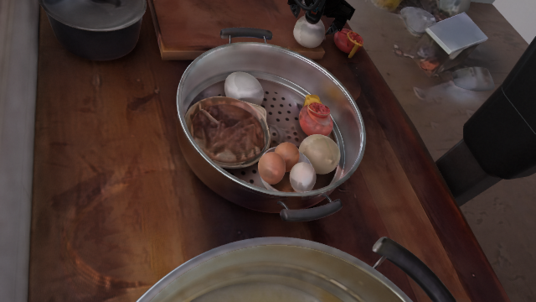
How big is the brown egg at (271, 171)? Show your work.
Actual span ≈ 5.4 cm
Edges: (271, 152), (271, 184)
Span in the image = 184 − 152 = 32 px
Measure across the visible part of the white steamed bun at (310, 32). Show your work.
Actual span ≈ 7.4 cm
Edges: (294, 28), (324, 36)
Span in the image = √((324 − 294)² + (36 − 28)²) = 31 px
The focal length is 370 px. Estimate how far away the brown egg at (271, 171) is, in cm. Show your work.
Distance from the camera = focal length × actual span / span in the image = 370 × 5.4 / 32 = 62.4 cm
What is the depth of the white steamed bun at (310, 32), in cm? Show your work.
Distance from the camera = focal length × actual span / span in the image = 370 × 7.4 / 31 = 88.3 cm
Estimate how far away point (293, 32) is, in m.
0.906
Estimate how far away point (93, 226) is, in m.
0.552
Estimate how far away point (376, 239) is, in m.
0.681
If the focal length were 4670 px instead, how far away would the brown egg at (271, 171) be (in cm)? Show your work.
Distance from the camera = focal length × actual span / span in the image = 4670 × 5.4 / 32 = 788.1 cm
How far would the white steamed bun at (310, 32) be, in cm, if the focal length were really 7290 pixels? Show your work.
Distance from the camera = focal length × actual span / span in the image = 7290 × 7.4 / 31 = 1740.2 cm
